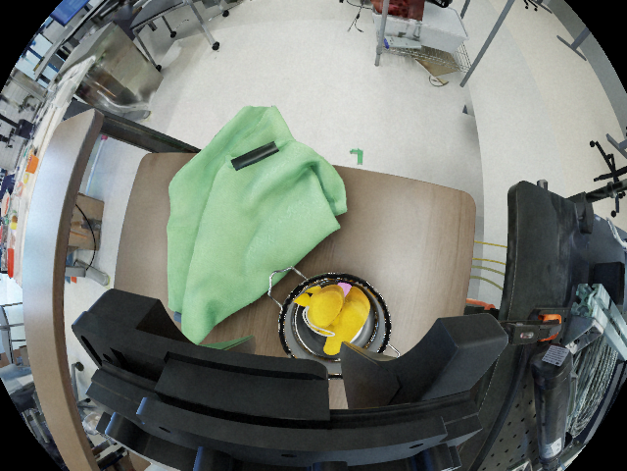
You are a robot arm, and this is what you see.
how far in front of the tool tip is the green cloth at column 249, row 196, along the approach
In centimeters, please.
About 12.0 cm
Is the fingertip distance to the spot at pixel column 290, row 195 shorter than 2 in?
Nope
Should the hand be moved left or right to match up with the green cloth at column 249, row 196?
Left
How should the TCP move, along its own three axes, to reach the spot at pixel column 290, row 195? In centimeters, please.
Left: 1.2 cm, up: 6.8 cm and forward: 12.0 cm
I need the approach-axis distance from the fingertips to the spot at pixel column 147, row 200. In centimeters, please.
About 15.6 cm
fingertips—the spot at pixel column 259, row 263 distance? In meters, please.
About 0.098 m
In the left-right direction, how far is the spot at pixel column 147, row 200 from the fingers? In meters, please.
Left: 0.215 m
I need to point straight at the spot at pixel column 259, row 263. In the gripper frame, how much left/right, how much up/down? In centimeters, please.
Left: 4.2 cm and up: 1.0 cm
